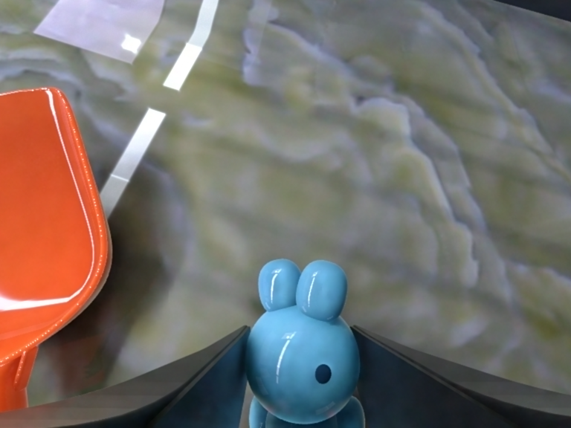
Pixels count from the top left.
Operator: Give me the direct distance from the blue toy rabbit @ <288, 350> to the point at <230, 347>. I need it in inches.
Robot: 0.7 inches.
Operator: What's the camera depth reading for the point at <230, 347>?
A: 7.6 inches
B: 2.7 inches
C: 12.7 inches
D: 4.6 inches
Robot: B
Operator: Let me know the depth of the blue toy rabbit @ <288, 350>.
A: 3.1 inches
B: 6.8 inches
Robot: A
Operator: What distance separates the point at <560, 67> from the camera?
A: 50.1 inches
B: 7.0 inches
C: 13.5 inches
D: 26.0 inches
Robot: B
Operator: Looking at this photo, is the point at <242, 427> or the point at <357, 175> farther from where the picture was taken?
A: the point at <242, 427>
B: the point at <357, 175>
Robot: B
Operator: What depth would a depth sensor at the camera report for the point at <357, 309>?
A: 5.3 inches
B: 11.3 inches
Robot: A
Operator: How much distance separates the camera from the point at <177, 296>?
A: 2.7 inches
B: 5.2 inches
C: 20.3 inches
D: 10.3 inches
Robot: B
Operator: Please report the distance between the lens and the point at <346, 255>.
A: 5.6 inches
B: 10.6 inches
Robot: A
